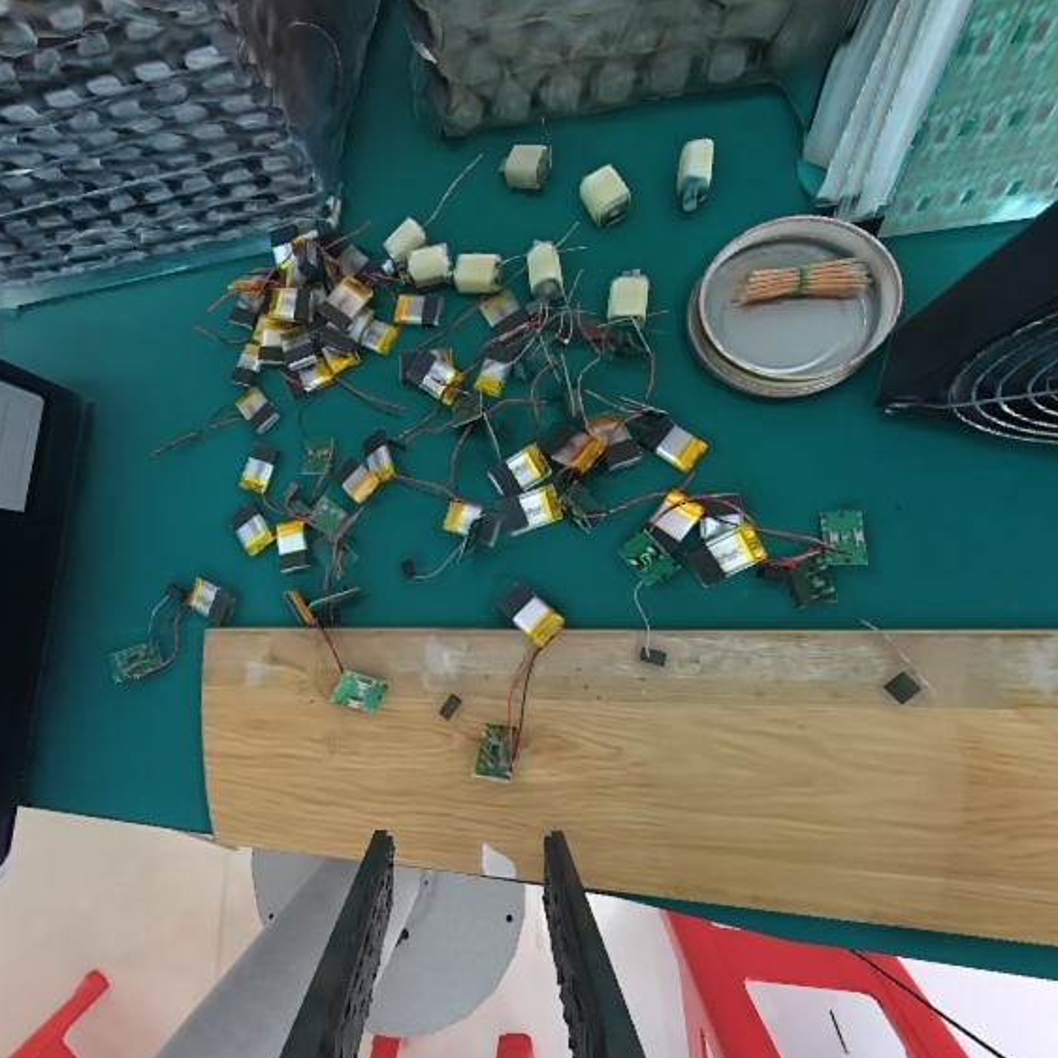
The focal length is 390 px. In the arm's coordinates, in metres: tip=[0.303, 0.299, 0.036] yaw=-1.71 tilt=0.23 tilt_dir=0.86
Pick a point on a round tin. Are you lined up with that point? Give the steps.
Round tin: pixel (812, 317)
Going straight down, the gripper lands at: (499, 767)
Offset right in the picture ≈ 0.165 m
Offset up in the picture ≈ 0.229 m
Picture right, in the arm's axes = (cos(yaw), sin(yaw)) = (cos(-1.71), sin(-1.71)) = (-0.139, -0.990)
Picture up, in the arm's axes = (-sin(yaw), cos(yaw)) = (0.990, -0.139)
Move = offset right × picture right + offset up × picture up = 0.165 × (-0.139, -0.990) + 0.229 × (0.990, -0.139) = (0.204, -0.195) m
Target = tip + move = (0.303, 0.299) + (0.204, -0.195) = (0.507, 0.104) m
Distance to move = √(0.204² + (-0.195)²) = 0.282 m
Lined up (within 0.02 m)? 0.282 ≥ 0.02, so no
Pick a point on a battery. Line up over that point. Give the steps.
Battery: pixel (255, 528)
Going straight down, the gripper lands at: (499, 767)
Offset right in the picture ≈ -0.156 m
Offset up in the picture ≈ 0.128 m
Picture right, in the arm's axes = (cos(yaw), sin(yaw)) = (cos(-1.71), sin(-1.71)) = (-0.139, -0.990)
Picture up, in the arm's axes = (-sin(yaw), cos(yaw)) = (0.990, -0.139)
Move = offset right × picture right + offset up × picture up = -0.156 × (-0.139, -0.990) + 0.128 × (0.990, -0.139) = (0.148, 0.137) m
Target = tip + move = (0.303, 0.299) + (0.148, 0.137) = (0.451, 0.436) m
Distance to move = √(0.148² + 0.137²) = 0.202 m
Already lined up (within 0.02 m)? 0.202 ≥ 0.02, so no
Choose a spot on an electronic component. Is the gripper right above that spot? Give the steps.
Electronic component: pixel (541, 627)
Going straight down, the gripper lands at: (499, 767)
Offset right in the picture ≈ 0.023 m
Offset up in the picture ≈ 0.069 m
Picture right, in the arm's axes = (cos(yaw), sin(yaw)) = (cos(-1.71), sin(-1.71)) = (-0.139, -0.990)
Picture up, in the arm's axes = (-sin(yaw), cos(yaw)) = (0.990, -0.139)
Move = offset right × picture right + offset up × picture up = 0.023 × (-0.139, -0.990) + 0.069 × (0.990, -0.139) = (0.065, -0.032) m
Target = tip + move = (0.303, 0.299) + (0.065, -0.032) = (0.368, 0.267) m
Distance to move = √(0.065² + (-0.032)²) = 0.072 m
Lined up (within 0.02 m)? 0.072 ≥ 0.02, so no
